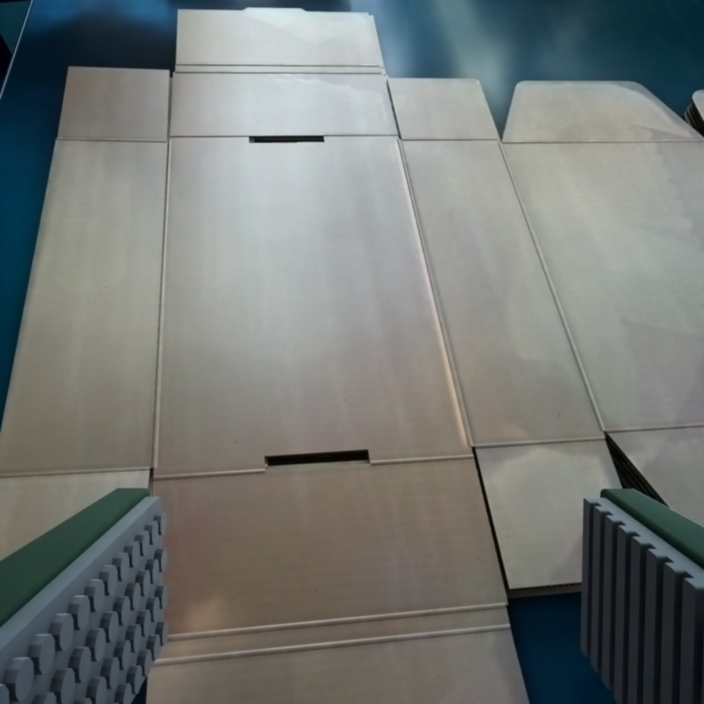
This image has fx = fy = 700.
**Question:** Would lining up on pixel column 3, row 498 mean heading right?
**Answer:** Nope

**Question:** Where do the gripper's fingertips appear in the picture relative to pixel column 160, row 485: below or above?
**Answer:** Below

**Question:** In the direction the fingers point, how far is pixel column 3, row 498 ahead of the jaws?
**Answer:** ~12.1 centimeters

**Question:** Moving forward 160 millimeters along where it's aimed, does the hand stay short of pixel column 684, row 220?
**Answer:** Yep

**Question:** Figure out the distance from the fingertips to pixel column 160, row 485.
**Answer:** ~14.9 centimeters

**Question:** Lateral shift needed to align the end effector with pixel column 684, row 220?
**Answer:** 15.4 centimeters right

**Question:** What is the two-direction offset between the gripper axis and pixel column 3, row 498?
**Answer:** 11.4 centimeters left and 2.3 centimeters down

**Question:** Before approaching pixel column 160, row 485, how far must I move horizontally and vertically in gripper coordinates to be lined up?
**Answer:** 6.7 centimeters left and 2.1 centimeters down

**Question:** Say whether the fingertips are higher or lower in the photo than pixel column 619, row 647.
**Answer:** Higher

